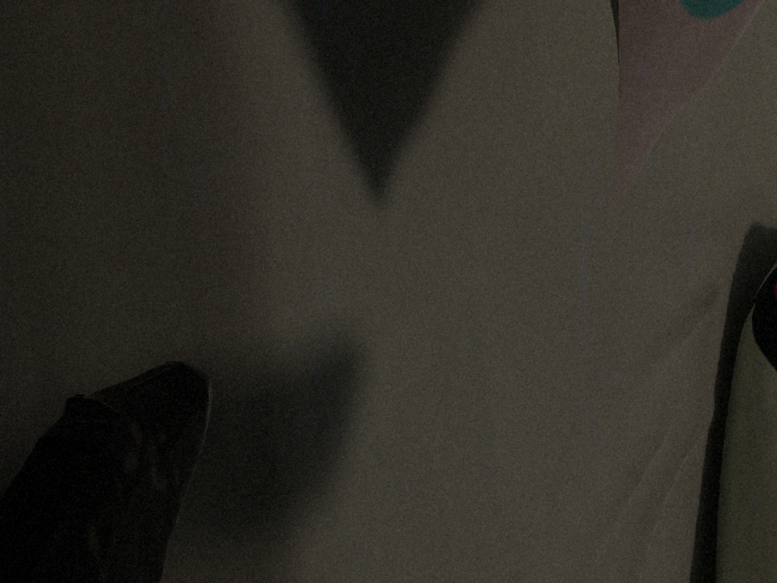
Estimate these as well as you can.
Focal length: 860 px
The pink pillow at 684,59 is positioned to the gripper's right.
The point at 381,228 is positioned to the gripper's left.
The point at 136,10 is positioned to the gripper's left.
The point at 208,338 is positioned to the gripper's left.
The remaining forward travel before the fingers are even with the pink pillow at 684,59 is 0.039 metres.
